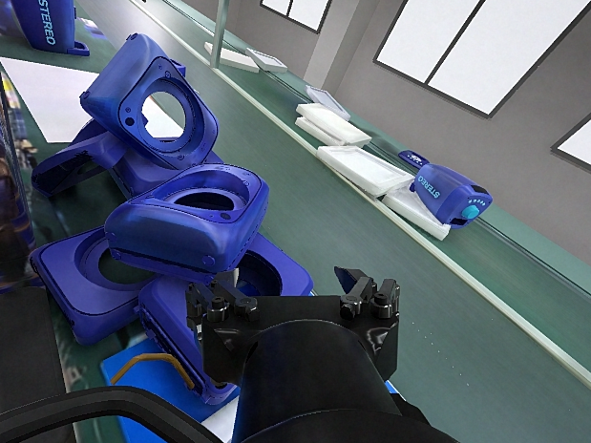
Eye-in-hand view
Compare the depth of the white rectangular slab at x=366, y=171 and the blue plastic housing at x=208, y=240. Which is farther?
the white rectangular slab
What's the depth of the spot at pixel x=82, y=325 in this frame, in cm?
28.0cm
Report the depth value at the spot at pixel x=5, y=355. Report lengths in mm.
580mm
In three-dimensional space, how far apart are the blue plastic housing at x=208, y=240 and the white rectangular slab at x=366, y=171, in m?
0.888m
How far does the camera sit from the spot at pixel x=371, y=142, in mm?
1521mm
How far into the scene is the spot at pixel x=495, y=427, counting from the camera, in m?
0.496m
